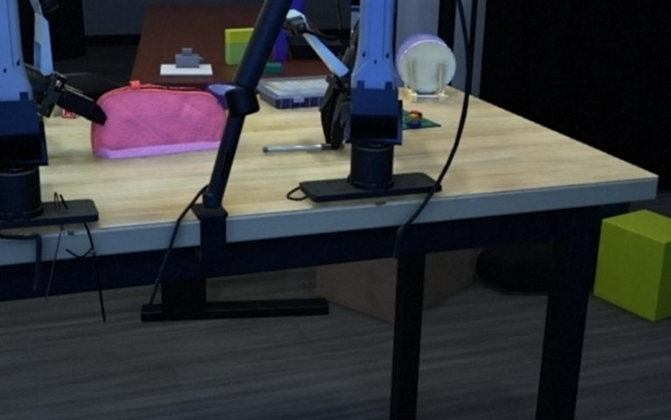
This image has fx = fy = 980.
What's the distance to the toy @ column 413, row 121 from the camera position in meters? A rough figure will do.
1.8 metres
How far away does pixel column 230, row 313 sit from the point where this was shot in meters? A rough figure will do.
3.1 metres
dist the zippered bag @ column 155, row 126 to pixel column 230, row 313 in meters? A rough figure will do.
1.6 metres
